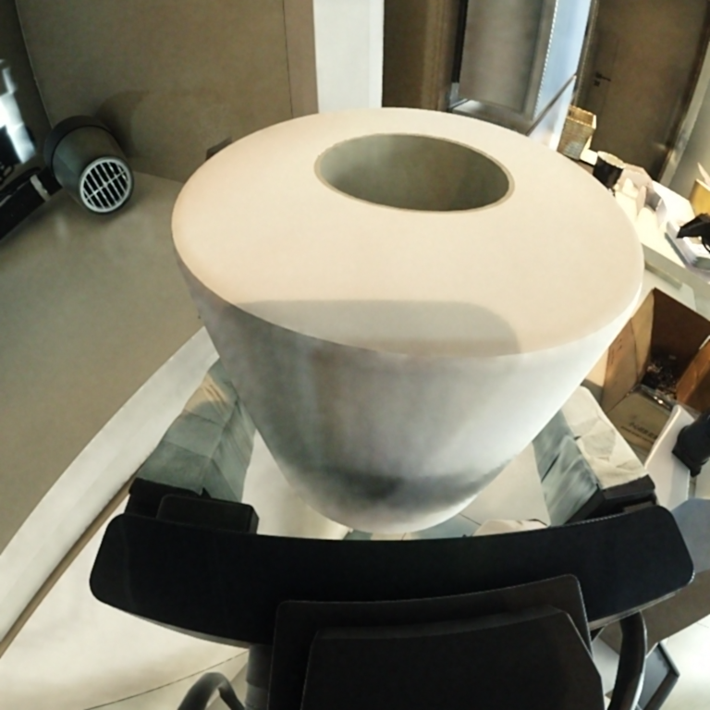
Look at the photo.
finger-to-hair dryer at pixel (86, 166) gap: 10.6 in
